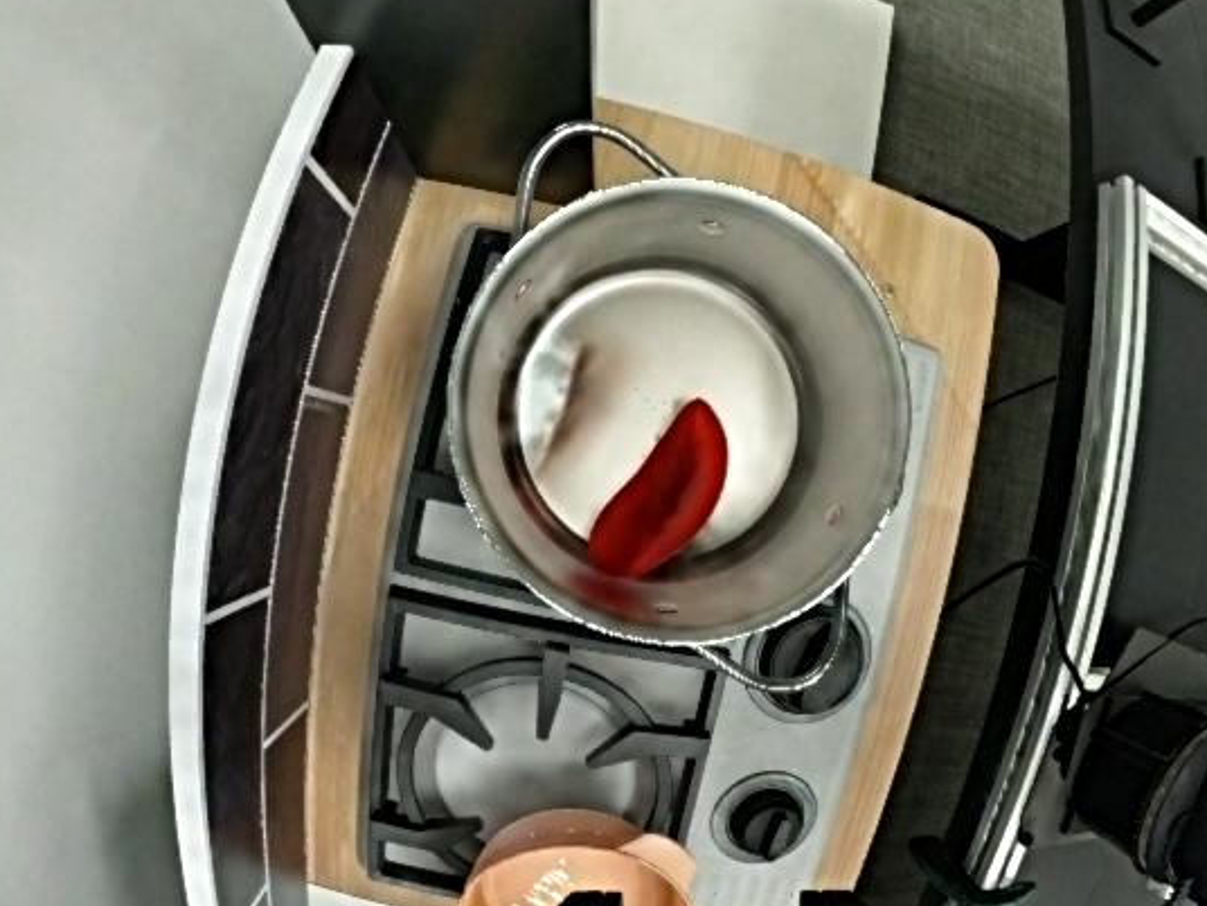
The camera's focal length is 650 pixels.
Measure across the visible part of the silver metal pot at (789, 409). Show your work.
Real size ≈ 13.0 cm
Edges: (462, 323), (900, 489)
Apparent size = √((900 - 462)² + (489 - 323)²) = 468 px
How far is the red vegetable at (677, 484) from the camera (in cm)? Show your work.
Real size ≈ 6.3 cm
Edges: (607, 574), (723, 428)
Apparent size = √((723 - 607)² + (574 - 428)²) = 186 px
Depth = focal length · real size / apparent size = 650 · 6.3 / 186 = 22.0 cm
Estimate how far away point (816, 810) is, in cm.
26.6
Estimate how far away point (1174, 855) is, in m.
0.242
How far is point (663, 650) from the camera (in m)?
0.242
